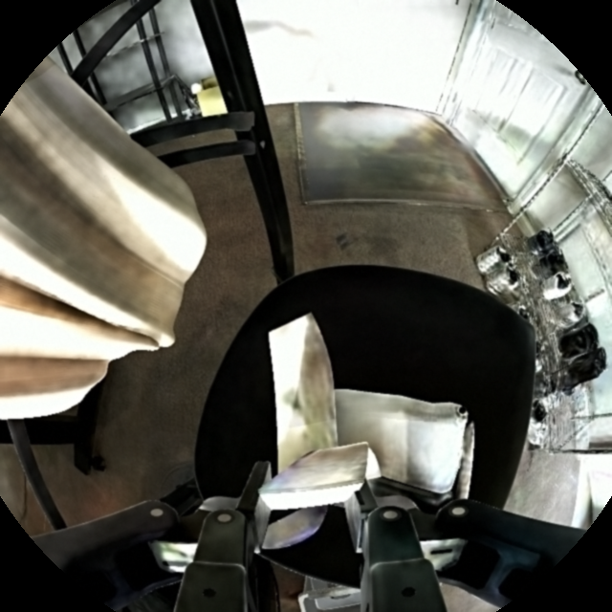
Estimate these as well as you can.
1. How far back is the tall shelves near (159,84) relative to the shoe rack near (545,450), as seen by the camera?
35.7 cm
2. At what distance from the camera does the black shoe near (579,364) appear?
50.2 cm
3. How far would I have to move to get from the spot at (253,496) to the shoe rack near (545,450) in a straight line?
110.9 cm
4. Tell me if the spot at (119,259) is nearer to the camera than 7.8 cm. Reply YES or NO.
NO
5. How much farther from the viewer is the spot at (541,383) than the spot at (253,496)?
52.9 cm
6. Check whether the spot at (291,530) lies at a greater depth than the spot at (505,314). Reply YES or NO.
NO
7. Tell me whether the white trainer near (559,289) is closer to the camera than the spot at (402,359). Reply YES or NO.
NO
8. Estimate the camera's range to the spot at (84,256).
9.7 cm
